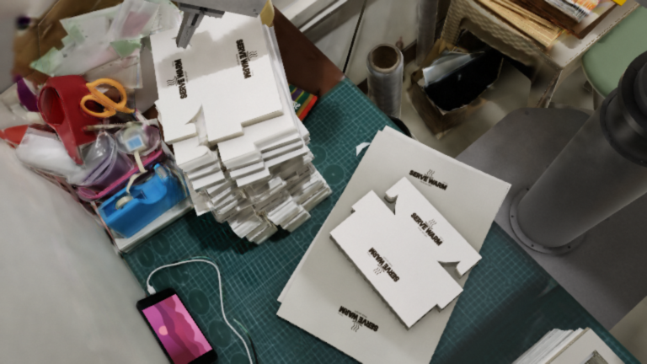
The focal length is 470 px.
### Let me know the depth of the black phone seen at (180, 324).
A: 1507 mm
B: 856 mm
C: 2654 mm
B

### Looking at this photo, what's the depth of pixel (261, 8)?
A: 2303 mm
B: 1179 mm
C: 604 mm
C

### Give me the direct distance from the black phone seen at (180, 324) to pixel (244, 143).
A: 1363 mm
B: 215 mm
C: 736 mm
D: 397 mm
D

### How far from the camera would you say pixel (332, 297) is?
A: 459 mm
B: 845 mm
B

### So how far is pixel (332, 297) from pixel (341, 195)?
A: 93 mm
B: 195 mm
B

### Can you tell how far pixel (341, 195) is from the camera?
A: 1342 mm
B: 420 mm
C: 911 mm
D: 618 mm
C

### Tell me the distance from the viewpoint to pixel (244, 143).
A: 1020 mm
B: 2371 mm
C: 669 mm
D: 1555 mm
C

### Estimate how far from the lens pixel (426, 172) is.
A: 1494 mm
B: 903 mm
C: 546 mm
B

